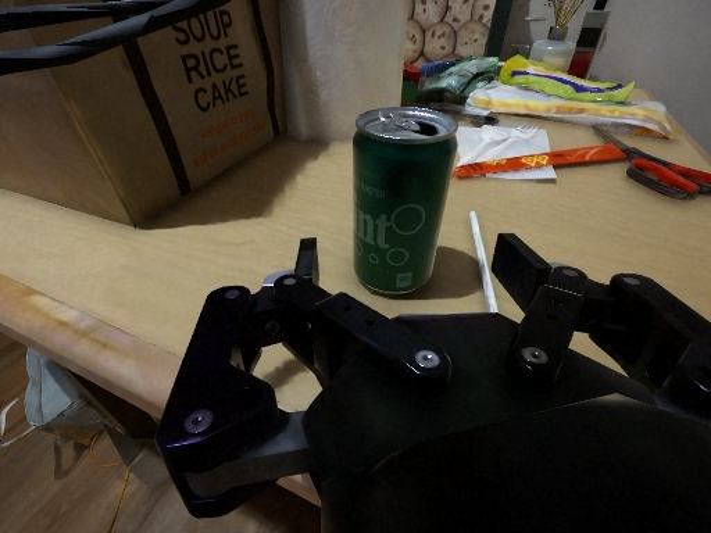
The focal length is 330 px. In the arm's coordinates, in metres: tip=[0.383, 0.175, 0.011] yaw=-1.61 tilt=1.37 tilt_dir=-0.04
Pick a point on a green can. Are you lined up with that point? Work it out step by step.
Green can: pixel (397, 197)
Going straight down, the gripper lands at: (392, 316)
Gap right in the picture ≈ -0.002 m
Gap up in the picture ≈ 0.015 m
Picture right, in the arm's axes = (cos(yaw), sin(yaw)) = (cos(-1.61), sin(-1.61)) = (-0.039, -0.999)
Picture up, in the arm's axes = (-sin(yaw), cos(yaw)) = (0.999, -0.039)
Move = gap right * picture right + gap up * picture up = -0.002 * (-0.039, -0.999) + 0.015 * (0.999, -0.039) = (0.015, 0.001) m
Target = tip + move = (0.383, 0.175) + (0.015, 0.001) = (0.398, 0.176) m
Distance to move = sqrt(0.015^2 + 0.001^2) = 0.015 m
Lined up (within 0.02 m)? 0.015 < 0.02, so yes
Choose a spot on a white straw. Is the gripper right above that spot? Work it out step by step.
White straw: pixel (477, 233)
Going straight down, the gripper lands at: (392, 316)
Gap right in the picture ≈ 0.080 m
Gap up in the picture ≈ 0.080 m
Picture right, in the arm's axes = (cos(yaw), sin(yaw)) = (cos(-1.61), sin(-1.61)) = (-0.039, -0.999)
Picture up, in the arm's axes = (-sin(yaw), cos(yaw)) = (0.999, -0.039)
Move = gap right * picture right + gap up * picture up = 0.080 * (-0.039, -0.999) + 0.080 * (0.999, -0.039) = (0.077, -0.083) m
Target = tip + move = (0.383, 0.175) + (0.077, -0.083) = (0.460, 0.092) m
Distance to move = sqrt(0.077^2 + (-0.083)^2) = 0.113 m
Lined up (within 0.02 m)? 0.113 >= 0.02, so no
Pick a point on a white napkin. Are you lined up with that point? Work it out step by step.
White napkin: pixel (463, 139)
Going straight down, the gripper lands at: (392, 316)
Gap right in the picture ≈ 0.137 m
Gap up in the picture ≈ 0.307 m
Picture right, in the arm's axes = (cos(yaw), sin(yaw)) = (cos(-1.61), sin(-1.61)) = (-0.039, -0.999)
Picture up, in the arm's axes = (-sin(yaw), cos(yaw)) = (0.999, -0.039)
Move = gap right * picture right + gap up * picture up = 0.137 * (-0.039, -0.999) + 0.307 * (0.999, -0.039) = (0.301, -0.149) m
Target = tip + move = (0.383, 0.175) + (0.301, -0.149) = (0.684, 0.026) m
Distance to move = sqrt(0.301^2 + (-0.149)^2) = 0.336 m
Lined up (within 0.02 m)? 0.336 >= 0.02, so no
